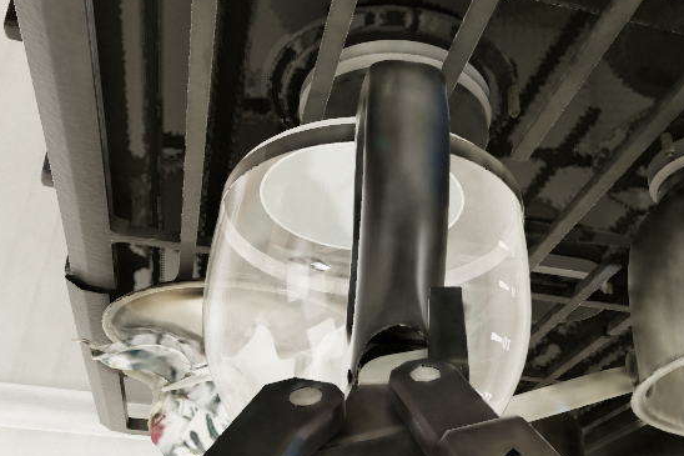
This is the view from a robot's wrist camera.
Along the approach direction, how far is the stove grates at (55,56) past the fingertips? Answer in cm.
=> 16.5 cm
Which horizontal and vertical shift centers the end effector on the stove grates at (55,56)? Answer in cm.
=> left 19.1 cm / up 4.3 cm
Gripper-to-spot at pixel (84,68) alignment offset, please. Answer in cm.
=> left 18.1 cm / up 3.8 cm
